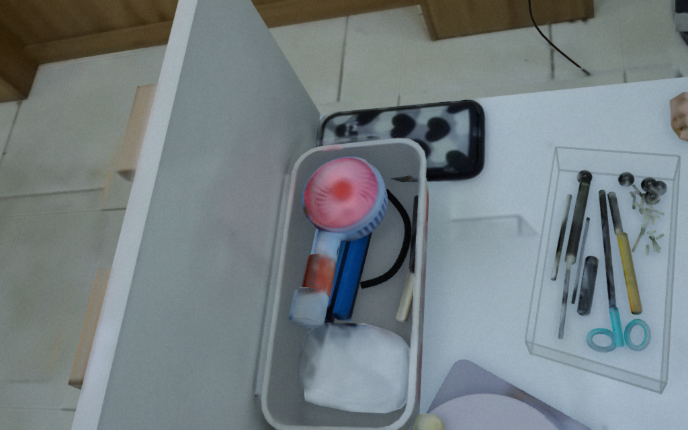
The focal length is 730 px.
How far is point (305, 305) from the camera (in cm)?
55.6
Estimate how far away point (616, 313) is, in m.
0.52
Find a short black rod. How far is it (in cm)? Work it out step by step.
Position in the image: (582, 304)
Edges: (583, 316), (592, 256)
Size in the image = √((592 − 583)² + (316 − 256)²) = 61 px
Physical size ≈ 4.7 cm
Depth = focal length × physical size ÷ size in the image = 730 × 4.7 ÷ 61 = 56.2 cm
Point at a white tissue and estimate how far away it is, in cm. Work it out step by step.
Position in the image: (359, 351)
Edges: (351, 411), (356, 323)
Size in the image = √((356 − 351)² + (411 − 323)²) = 88 px
Physical size ≈ 6.6 cm
Depth = focal length × physical size ÷ size in the image = 730 × 6.6 ÷ 88 = 54.8 cm
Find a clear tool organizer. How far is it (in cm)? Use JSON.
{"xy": [572, 158], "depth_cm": 58.4}
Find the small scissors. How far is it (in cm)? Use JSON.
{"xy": [615, 316], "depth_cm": 52.3}
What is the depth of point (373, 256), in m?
0.62
